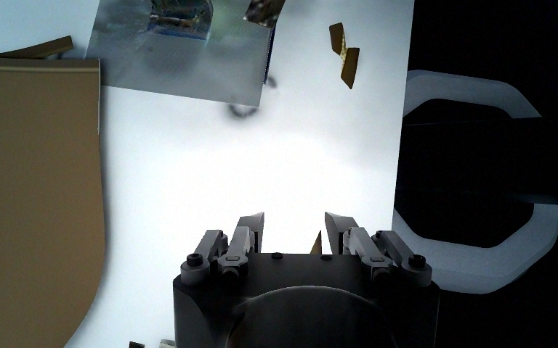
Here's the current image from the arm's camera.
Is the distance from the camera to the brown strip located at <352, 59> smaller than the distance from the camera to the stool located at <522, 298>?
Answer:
Yep
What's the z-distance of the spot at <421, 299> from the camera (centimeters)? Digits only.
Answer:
11.2
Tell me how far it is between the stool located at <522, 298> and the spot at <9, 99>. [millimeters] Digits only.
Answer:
1160
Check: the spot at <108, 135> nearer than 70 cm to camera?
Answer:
Yep
